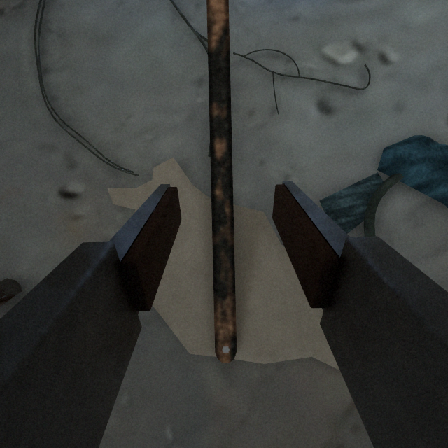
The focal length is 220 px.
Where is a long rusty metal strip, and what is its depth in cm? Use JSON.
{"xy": [221, 145], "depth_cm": 11.8}
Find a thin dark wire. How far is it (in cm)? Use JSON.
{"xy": [172, 1], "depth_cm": 15.9}
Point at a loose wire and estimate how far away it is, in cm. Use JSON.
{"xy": [40, 79], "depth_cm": 14.9}
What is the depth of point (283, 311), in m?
0.123
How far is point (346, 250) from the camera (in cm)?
4.0
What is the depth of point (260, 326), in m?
0.122
